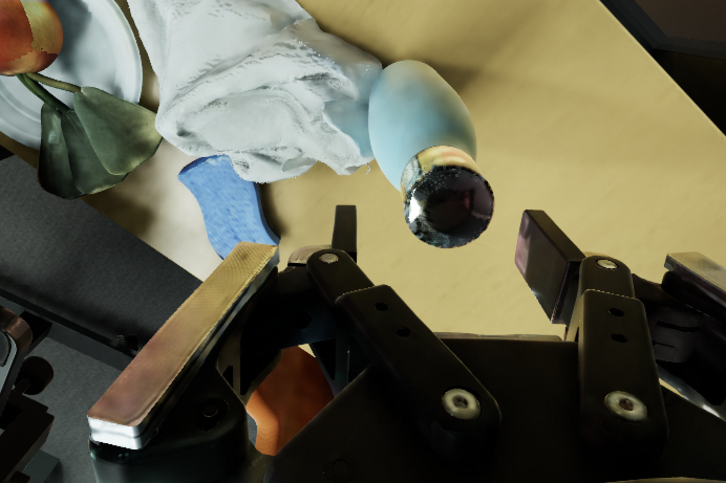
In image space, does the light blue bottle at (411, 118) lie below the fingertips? nope
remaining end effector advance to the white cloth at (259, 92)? approximately 234 millimetres
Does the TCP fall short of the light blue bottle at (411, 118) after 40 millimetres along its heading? yep
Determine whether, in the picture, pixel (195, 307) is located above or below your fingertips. below
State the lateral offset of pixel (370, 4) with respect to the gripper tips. 16 millimetres to the left
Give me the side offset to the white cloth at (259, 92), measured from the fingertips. 107 millimetres to the left
